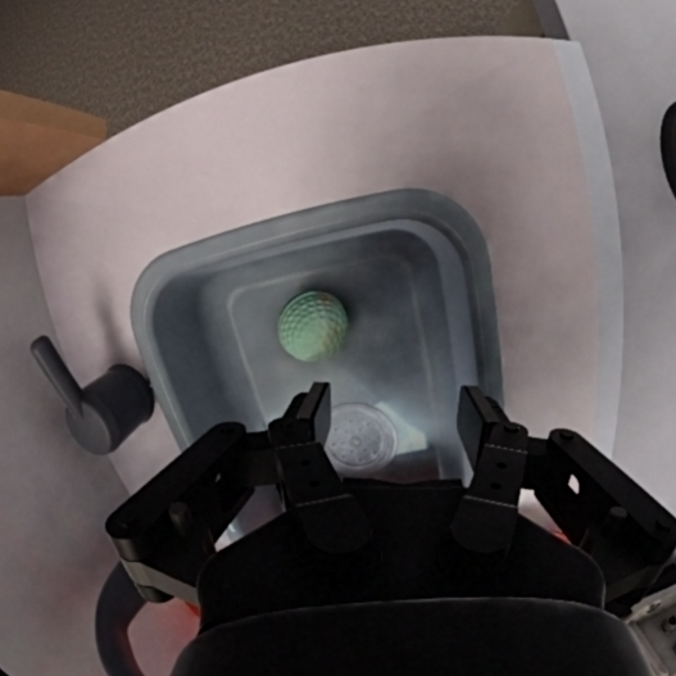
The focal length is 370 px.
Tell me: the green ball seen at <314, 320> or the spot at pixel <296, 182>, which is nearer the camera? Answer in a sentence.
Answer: Comparing the green ball seen at <314, 320> with the spot at pixel <296, 182>, the nearer to the camera is the spot at pixel <296, 182>.
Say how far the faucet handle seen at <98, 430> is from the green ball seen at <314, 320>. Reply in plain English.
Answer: Straight-line distance, the faucet handle seen at <98, 430> to the green ball seen at <314, 320>: 4.9in.
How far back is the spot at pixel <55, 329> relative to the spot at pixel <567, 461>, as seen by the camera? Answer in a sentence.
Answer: Behind the spot at pixel <567, 461>, at a greater camera distance, sits the spot at pixel <55, 329>, by 3.7in.
